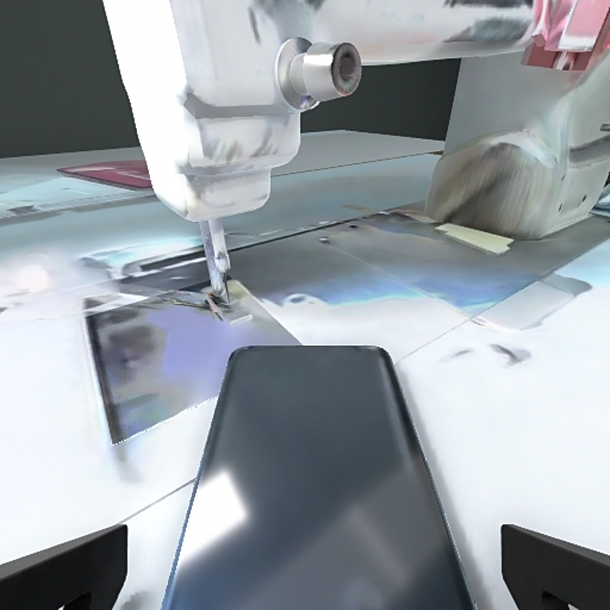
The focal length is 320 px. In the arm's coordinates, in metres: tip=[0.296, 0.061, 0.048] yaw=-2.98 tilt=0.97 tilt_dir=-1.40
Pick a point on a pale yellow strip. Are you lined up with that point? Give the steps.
Pale yellow strip: pixel (487, 243)
Spot straight below the gripper: (314, 564)
Offset right in the picture ~ 0.154 m
Offset up in the picture ~ 0.223 m
Picture right, in the arm's axes = (cos(yaw), sin(yaw)) = (cos(-2.98), sin(-2.98)) = (-0.987, -0.161)
Picture up, in the arm's axes = (-sin(yaw), cos(yaw)) = (0.161, -0.987)
Move = offset right * picture right + offset up * picture up = 0.154 * (-0.987, -0.161) + 0.223 * (0.161, -0.987) = (-0.116, -0.245) m
Goal = tip + move = (0.296, 0.061) + (-0.116, -0.245) = (0.180, -0.184) m
Distance to move = sqrt((-0.116)**2 + (-0.245)**2) = 0.271 m
Lined up (within 0.02 m)? 0.271 >= 0.02, so no
